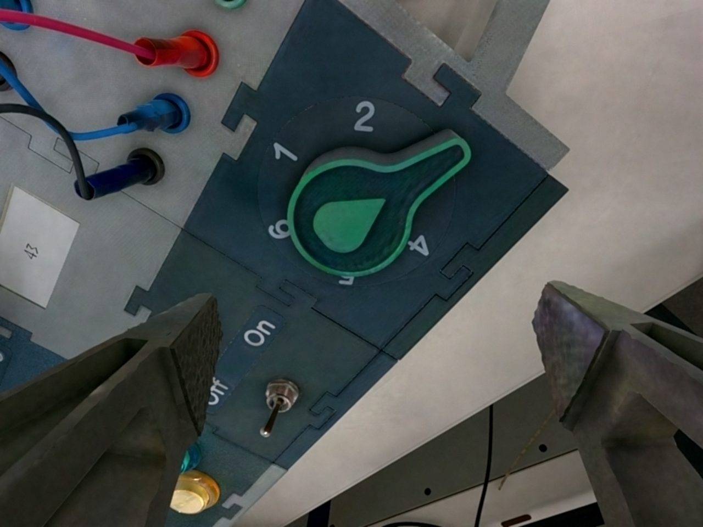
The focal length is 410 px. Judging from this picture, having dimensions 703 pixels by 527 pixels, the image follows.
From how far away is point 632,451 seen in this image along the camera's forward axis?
6.8 centimetres

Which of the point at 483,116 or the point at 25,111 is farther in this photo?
the point at 483,116

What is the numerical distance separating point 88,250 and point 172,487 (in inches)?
5.43

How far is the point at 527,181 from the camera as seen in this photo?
0.148 meters

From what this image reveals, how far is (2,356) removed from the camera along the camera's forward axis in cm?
20.4

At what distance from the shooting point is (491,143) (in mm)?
143

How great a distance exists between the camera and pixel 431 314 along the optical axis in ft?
0.578

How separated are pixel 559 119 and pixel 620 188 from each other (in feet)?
0.182

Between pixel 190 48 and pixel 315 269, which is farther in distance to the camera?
pixel 315 269

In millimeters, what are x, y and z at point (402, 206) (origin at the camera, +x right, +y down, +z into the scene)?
(17, -19, 135)

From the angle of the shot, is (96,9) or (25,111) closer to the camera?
(25,111)

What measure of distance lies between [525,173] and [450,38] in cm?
9.9

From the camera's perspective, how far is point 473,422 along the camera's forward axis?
510 mm

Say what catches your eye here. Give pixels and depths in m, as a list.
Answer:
- black wire [76,162]: 0.119 m
- red wire [29,18]: 0.085 m
- blue wire [18,85]: 0.099 m

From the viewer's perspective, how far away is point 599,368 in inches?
2.68

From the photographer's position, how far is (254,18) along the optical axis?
131mm

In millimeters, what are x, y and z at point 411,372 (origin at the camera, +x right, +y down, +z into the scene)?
(44, 80, 303)

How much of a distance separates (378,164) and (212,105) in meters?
0.064
